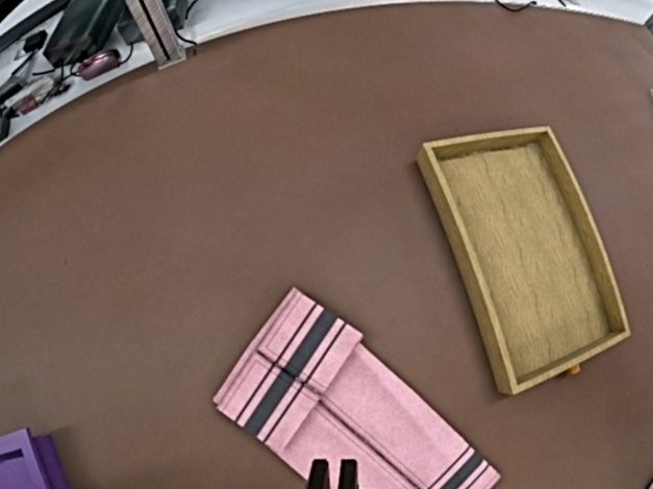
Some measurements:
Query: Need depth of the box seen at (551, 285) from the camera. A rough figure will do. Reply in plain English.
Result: From the lens, the box seen at (551, 285) is about 17 in away.
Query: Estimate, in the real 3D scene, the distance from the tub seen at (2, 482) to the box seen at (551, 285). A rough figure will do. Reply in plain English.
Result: The distance from the tub seen at (2, 482) to the box seen at (551, 285) is 34 in.
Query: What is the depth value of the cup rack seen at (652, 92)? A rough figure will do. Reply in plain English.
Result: The depth at the cup rack seen at (652, 92) is 22 in.
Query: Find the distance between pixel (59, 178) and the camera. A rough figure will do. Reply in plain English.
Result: Seen from the camera, pixel (59, 178) lies at a depth of 19 in.
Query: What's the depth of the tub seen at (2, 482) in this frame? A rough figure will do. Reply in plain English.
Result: The camera sees the tub seen at (2, 482) at a depth of 13 in.
